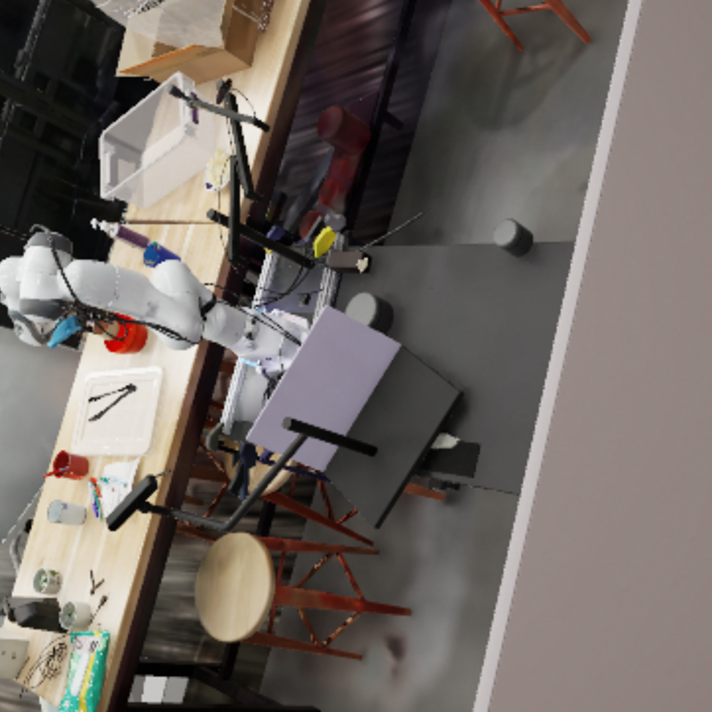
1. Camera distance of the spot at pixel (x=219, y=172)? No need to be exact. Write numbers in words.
Ten feet
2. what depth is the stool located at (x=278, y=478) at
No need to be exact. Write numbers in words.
Ten feet
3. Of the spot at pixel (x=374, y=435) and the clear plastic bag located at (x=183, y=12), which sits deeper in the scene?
The clear plastic bag located at (x=183, y=12)
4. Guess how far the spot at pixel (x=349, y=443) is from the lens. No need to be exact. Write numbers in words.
Seven feet
